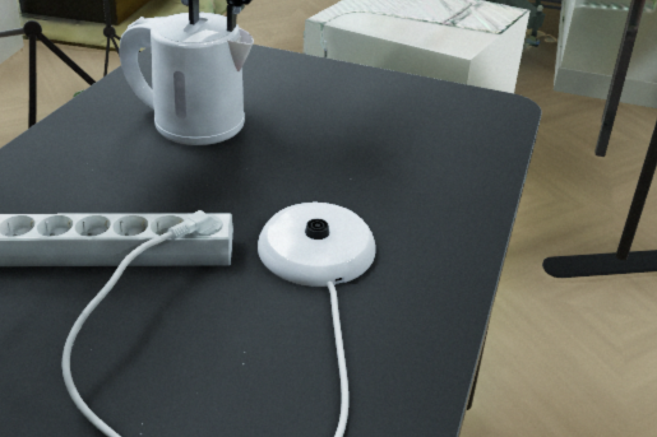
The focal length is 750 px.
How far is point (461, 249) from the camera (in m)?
0.900
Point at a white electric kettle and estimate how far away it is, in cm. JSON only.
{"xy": [203, 56], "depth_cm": 101.5}
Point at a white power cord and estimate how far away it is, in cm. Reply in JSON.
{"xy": [123, 265], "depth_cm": 75.0}
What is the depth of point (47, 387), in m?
0.704
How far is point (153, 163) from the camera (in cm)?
103.8
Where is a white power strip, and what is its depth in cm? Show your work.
Position in the image: (22, 236)
Edge pixels: (52, 214), (52, 266)
Apparent size = 266 - 214 = 52 px
True size ~ 6.0 cm
Distance from the camera = focal length * true size / apparent size = 750 * 6.0 / 52 = 86.5 cm
